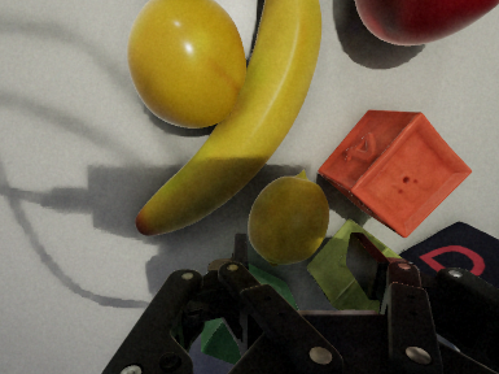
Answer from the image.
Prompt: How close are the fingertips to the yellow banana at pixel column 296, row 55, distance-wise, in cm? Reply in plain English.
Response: Around 10.1 centimetres, I'd say.

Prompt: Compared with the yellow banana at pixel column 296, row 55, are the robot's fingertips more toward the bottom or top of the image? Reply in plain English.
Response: The robot's fingertips are nearer the bottom of the image than the yellow banana at pixel column 296, row 55.

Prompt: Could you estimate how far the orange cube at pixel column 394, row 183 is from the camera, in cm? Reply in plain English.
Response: Around 16.6 centimetres.

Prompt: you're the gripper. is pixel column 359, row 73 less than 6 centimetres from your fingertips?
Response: no

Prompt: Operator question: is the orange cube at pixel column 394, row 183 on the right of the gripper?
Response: yes

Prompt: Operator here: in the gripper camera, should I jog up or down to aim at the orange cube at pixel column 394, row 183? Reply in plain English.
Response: The gripper should go up.

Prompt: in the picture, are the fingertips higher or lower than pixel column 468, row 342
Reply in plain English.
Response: The fingertips are higher in the picture.

